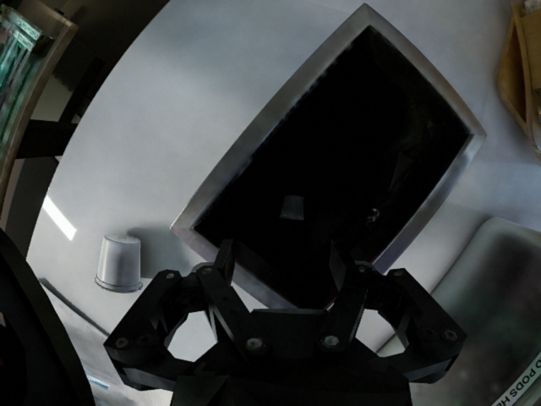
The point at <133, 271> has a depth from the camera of 0.209 m.
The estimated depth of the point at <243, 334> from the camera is 0.083 m.
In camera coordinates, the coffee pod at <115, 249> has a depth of 0.197 m.
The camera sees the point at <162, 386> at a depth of 0.074 m.
